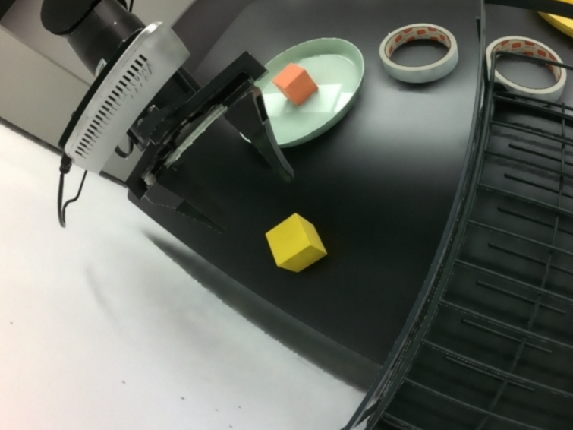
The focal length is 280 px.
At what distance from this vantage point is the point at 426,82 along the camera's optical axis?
0.247m

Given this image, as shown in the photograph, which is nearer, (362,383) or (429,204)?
(429,204)

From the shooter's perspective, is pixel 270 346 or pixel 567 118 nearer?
pixel 567 118

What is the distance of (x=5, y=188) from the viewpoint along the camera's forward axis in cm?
26.2

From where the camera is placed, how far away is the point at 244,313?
1.183 feet

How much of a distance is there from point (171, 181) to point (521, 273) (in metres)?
0.267

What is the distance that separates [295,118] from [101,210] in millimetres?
510

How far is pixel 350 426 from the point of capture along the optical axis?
79 millimetres

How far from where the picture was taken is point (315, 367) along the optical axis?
26.3cm

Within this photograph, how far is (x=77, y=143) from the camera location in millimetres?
110

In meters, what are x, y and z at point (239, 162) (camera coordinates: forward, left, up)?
(0.358, 0.062, 0.068)

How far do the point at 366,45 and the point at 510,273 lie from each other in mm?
320

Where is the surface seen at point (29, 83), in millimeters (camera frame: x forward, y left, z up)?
(1027, 1552, 779)

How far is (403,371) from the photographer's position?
0.119 metres

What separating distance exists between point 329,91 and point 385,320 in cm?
26.0

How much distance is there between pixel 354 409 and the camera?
0.190 m

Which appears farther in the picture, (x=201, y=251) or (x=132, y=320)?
(x=201, y=251)
